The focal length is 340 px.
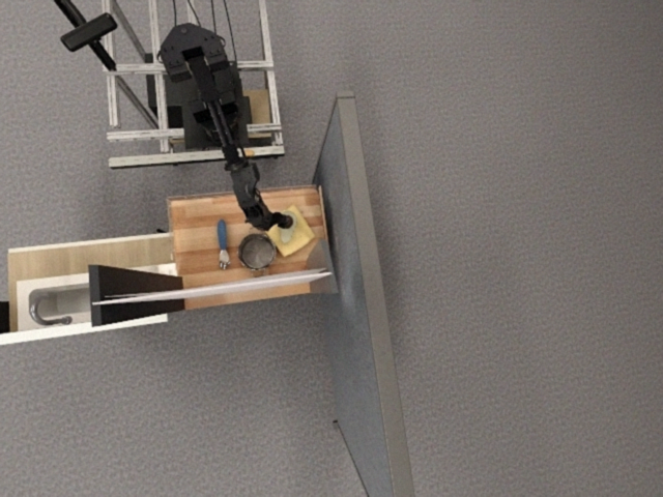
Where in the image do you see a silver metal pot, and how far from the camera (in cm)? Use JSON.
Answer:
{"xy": [263, 246], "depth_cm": 91.4}

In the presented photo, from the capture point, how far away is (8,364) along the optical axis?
51.57 inches

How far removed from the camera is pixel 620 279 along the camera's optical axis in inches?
69.12

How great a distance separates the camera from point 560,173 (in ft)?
5.855

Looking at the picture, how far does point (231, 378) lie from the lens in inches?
55.94

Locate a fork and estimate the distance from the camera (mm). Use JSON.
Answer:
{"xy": [221, 234], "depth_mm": 887}

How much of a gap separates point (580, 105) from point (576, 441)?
5.749 ft

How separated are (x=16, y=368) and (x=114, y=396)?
384mm

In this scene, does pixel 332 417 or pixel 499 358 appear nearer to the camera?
pixel 332 417

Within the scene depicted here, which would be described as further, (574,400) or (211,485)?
(574,400)

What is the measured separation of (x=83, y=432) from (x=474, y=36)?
8.561 feet

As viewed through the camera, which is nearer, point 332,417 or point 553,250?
point 332,417

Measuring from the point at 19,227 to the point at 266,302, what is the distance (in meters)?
1.054

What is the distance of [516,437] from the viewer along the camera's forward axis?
1.568 meters

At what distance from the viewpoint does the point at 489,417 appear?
156.1cm

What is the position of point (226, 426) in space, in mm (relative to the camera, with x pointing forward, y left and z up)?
(1395, 437, -739)

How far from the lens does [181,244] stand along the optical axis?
885mm

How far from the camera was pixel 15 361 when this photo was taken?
1314mm

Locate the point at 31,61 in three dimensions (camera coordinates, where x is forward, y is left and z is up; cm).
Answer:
(146.5, 131.1, 81.7)
